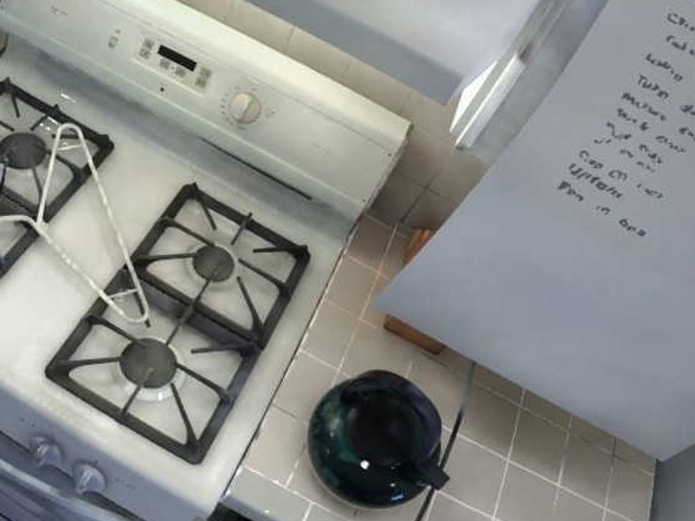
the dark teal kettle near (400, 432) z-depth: 40.6 inches
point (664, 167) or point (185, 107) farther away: Point (185, 107)
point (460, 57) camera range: 24.3 inches
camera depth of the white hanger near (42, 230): 41.7 inches
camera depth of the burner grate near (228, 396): 41.3 inches
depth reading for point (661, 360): 37.5 inches
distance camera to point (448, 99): 24.9 inches
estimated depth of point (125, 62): 45.3 inches
